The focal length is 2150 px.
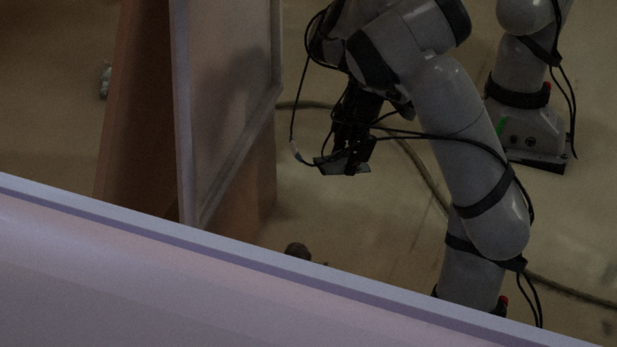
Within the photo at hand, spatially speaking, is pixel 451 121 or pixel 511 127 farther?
pixel 511 127

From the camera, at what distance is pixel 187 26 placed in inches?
134.87

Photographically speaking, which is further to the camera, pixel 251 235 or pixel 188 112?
pixel 251 235

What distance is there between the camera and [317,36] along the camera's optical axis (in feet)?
12.77

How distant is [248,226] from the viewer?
4.03 m

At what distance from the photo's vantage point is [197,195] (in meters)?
3.58

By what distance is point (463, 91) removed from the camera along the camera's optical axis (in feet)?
11.50

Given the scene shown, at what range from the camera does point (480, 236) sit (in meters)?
3.57

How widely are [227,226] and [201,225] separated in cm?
25.4

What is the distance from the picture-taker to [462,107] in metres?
3.51

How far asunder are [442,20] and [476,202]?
0.31 metres

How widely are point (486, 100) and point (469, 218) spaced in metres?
0.99

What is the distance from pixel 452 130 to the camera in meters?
3.52

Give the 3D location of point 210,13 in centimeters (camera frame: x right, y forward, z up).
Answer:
(-16.6, 362.2, 27.0)

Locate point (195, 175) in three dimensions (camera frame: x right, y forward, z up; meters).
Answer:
(-0.187, 3.563, -0.003)

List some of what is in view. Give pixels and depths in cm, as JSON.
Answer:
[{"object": "olive-beige hose", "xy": [595, 299], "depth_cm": 410.2}]

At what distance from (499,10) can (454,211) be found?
0.77 m

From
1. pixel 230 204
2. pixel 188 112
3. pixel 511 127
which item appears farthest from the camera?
pixel 511 127
